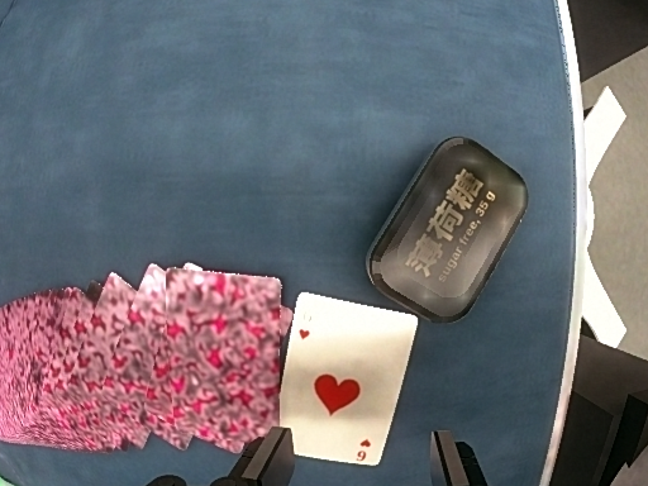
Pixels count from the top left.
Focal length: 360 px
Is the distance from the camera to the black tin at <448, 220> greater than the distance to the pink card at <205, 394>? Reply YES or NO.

NO

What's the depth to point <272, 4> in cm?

15.9

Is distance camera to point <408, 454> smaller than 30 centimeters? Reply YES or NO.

YES

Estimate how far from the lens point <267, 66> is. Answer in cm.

16.0

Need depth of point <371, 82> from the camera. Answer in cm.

15.9

